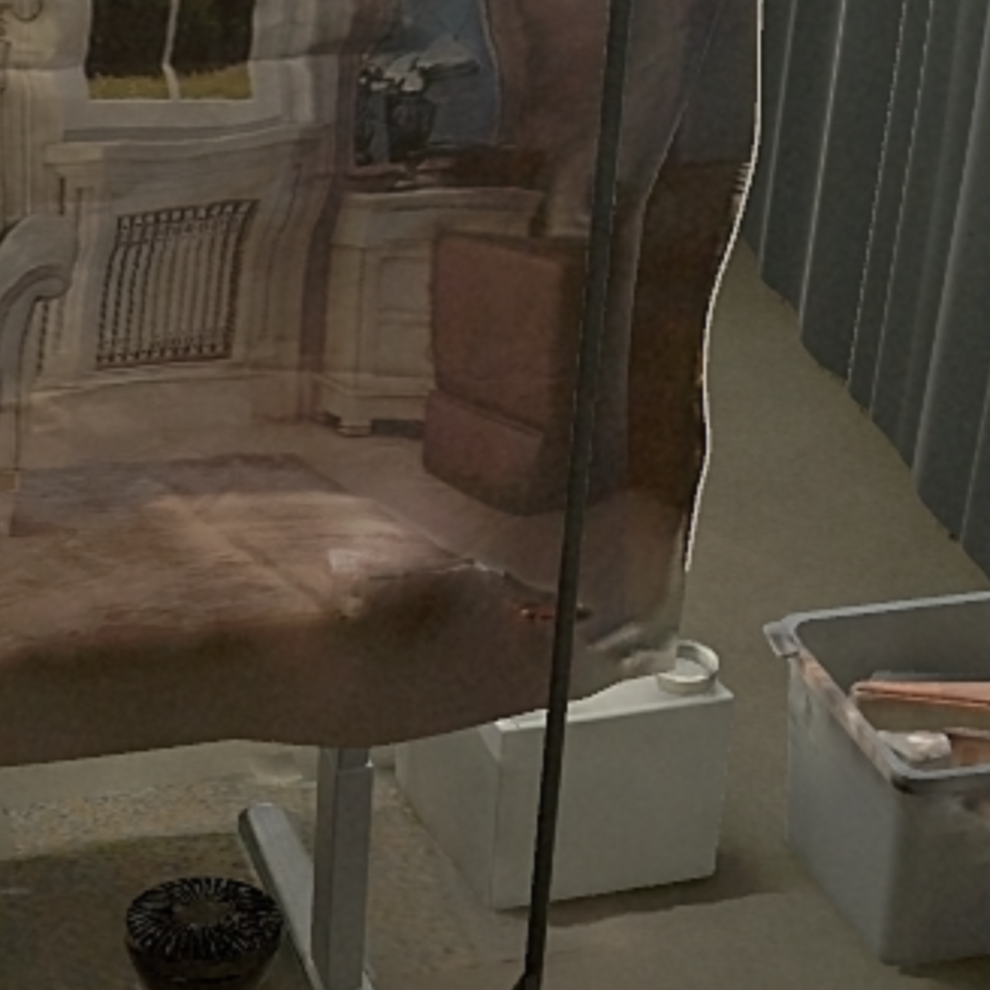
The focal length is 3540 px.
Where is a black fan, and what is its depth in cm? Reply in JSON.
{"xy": [173, 922], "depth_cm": 452.3}
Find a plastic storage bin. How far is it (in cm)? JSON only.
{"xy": [870, 843], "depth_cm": 454.7}
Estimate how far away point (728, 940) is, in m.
4.64
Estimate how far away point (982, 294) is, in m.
5.17
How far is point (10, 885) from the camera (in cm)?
471.5
